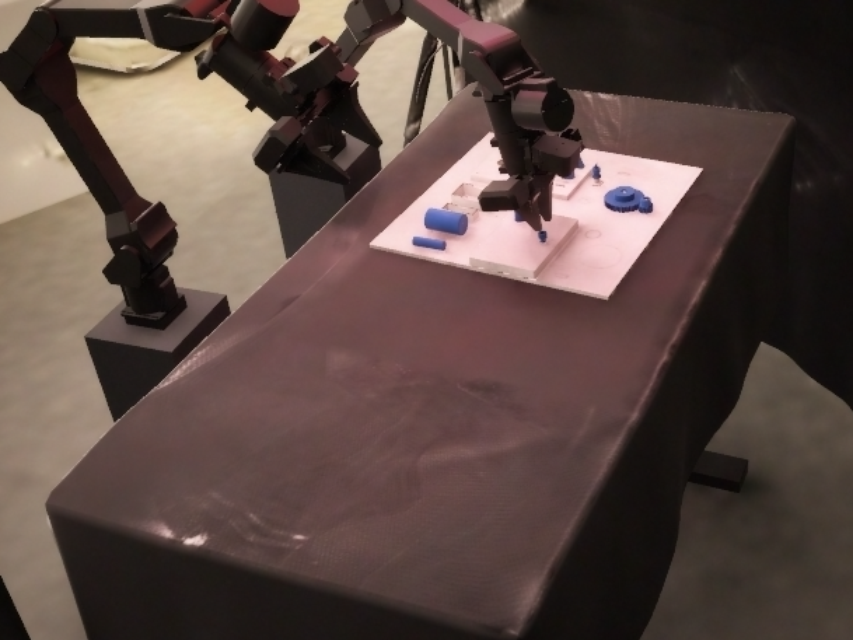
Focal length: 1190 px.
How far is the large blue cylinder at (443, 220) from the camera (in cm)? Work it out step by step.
True size ≈ 6.5 cm
Endpoints: (424, 217), (467, 225)
Size in the image = √((467 - 424)² + (225 - 217)²) = 44 px
Depth = focal length · true size / size in the image = 1190 · 6.5 / 44 = 175.8 cm
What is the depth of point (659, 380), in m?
1.47
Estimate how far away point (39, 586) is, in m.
2.27
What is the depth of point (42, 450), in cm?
259.2
